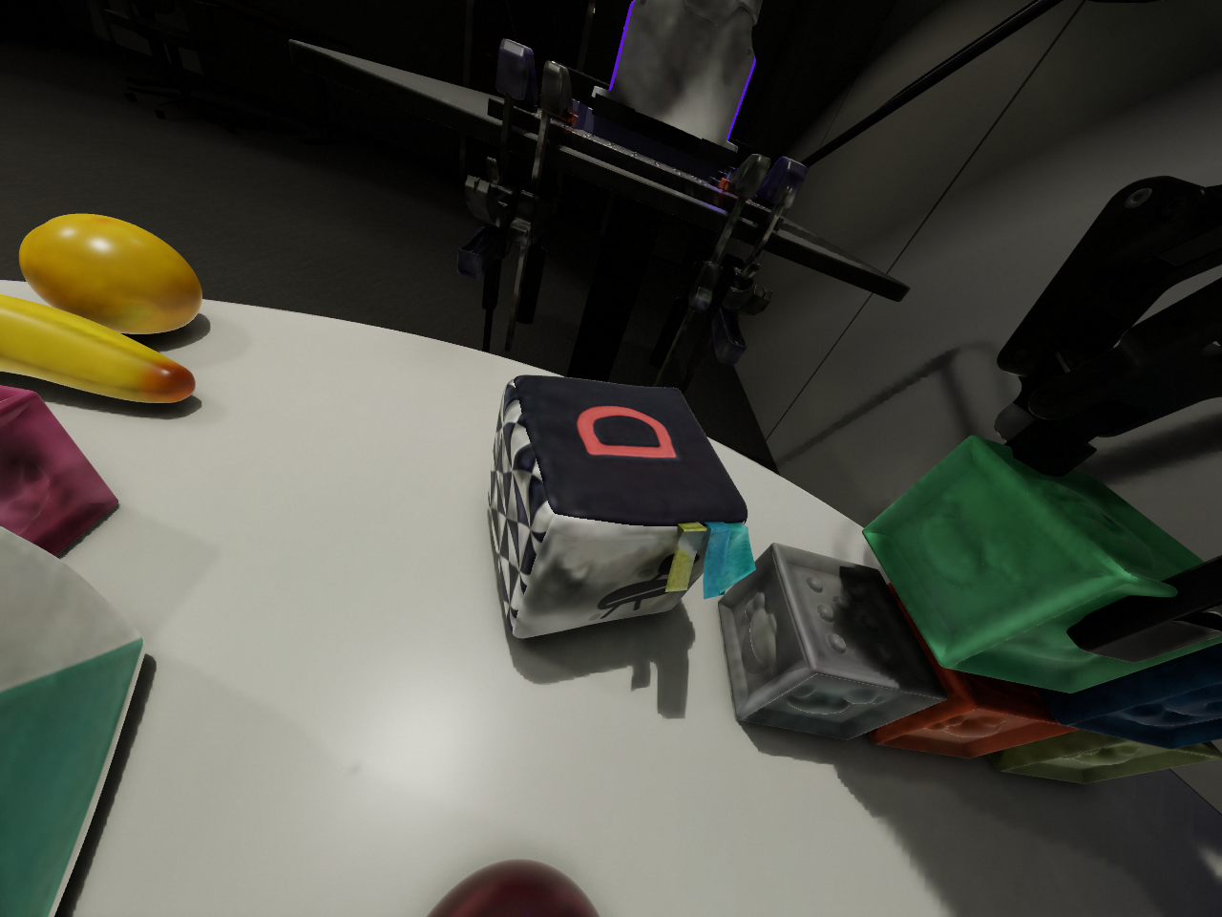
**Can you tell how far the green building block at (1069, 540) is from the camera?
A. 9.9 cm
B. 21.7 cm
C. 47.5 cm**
A. 9.9 cm

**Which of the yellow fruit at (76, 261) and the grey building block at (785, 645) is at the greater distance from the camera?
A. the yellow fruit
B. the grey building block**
A. the yellow fruit

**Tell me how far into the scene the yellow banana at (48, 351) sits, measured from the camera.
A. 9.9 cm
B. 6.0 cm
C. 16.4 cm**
C. 16.4 cm

